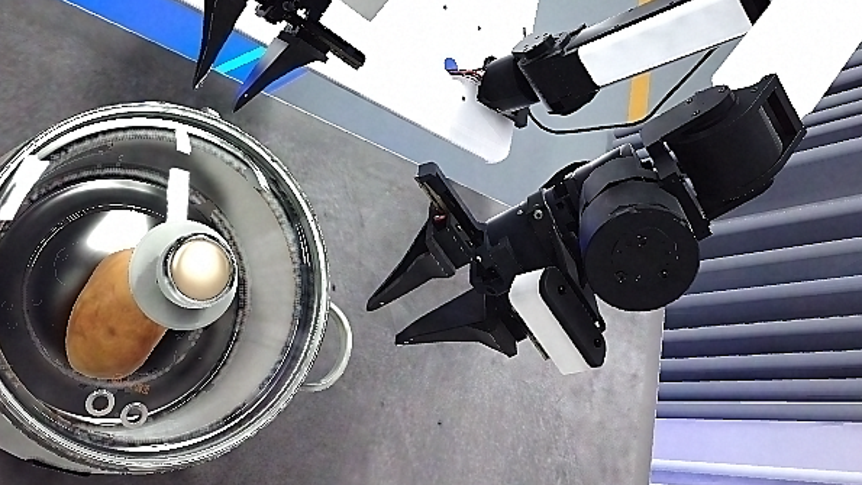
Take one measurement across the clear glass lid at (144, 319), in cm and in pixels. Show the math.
Physical size: about 23.2 cm
Opposite edges: (144, 102), (144, 469)
Size in pixels = 469 - 102 = 367 px
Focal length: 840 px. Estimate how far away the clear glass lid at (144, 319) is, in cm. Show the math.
Depth = focal length * physical size / size in pixels = 840 * 23.2 / 367 = 53.1 cm
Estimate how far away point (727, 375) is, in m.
1.778
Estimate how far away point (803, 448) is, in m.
1.582
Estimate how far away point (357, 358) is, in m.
0.785
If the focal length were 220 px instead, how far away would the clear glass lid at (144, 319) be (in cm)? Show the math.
Depth = focal length * physical size / size in pixels = 220 * 23.2 / 367 = 13.9 cm
